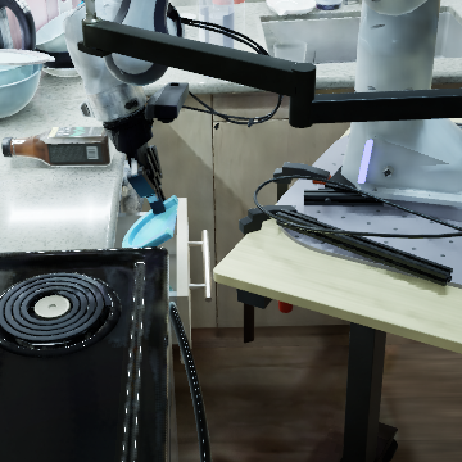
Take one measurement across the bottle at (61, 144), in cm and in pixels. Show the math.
Actual size ~ 7.8 cm
Endpoints: (61, 127), (62, 166)
Size in the image = sqrt((62 - 61)**2 + (166 - 127)**2) = 39 px
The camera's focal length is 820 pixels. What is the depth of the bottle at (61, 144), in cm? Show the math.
Depth = focal length * actual size / size in the image = 820 * 7.8 / 39 = 164.0 cm
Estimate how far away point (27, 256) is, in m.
1.236
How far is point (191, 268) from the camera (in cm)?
224.1
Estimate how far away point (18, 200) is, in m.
1.508
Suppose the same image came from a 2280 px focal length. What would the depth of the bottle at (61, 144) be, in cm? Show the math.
Depth = focal length * actual size / size in the image = 2280 * 7.8 / 39 = 456.0 cm
